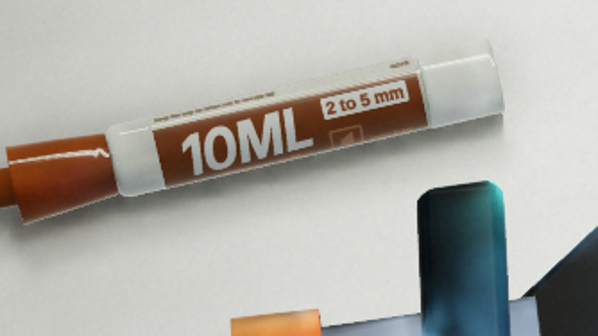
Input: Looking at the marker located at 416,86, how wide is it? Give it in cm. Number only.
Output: 1.7
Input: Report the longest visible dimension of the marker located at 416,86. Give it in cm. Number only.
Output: 9.2
